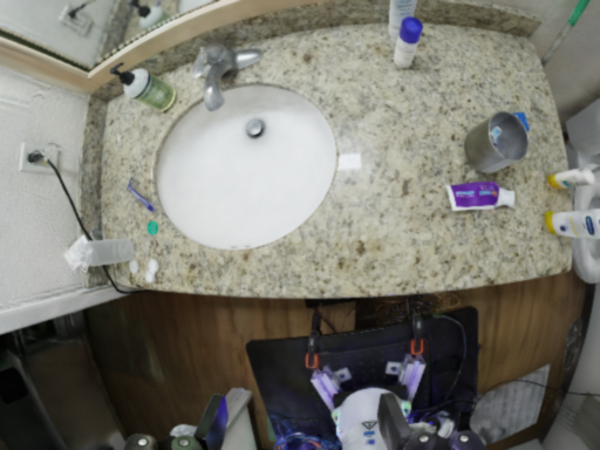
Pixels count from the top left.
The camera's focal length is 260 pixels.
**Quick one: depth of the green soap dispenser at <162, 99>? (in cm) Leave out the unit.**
47.8

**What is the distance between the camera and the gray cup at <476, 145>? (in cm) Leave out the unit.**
33.1

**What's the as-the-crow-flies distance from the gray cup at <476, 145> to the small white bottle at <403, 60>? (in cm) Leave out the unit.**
20.4

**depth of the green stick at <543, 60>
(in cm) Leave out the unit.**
32.6

